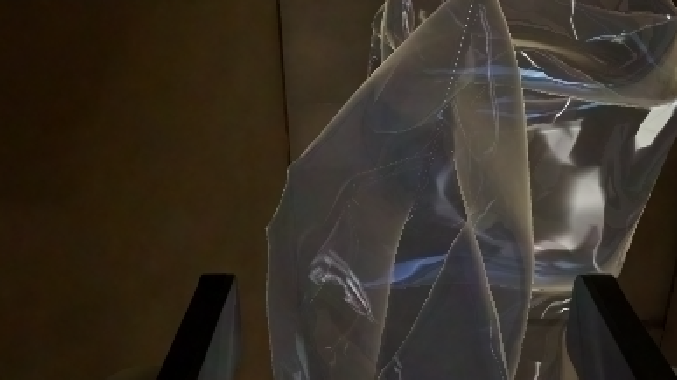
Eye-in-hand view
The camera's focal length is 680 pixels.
the clear plastic packaging at (383,279) depth estimate: 13.0 centimeters
pixel (261,70) depth estimate: 29.0 centimeters
pixel (658,256) depth estimate: 34.6 centimeters
pixel (200,175) depth estimate: 22.0 centimeters
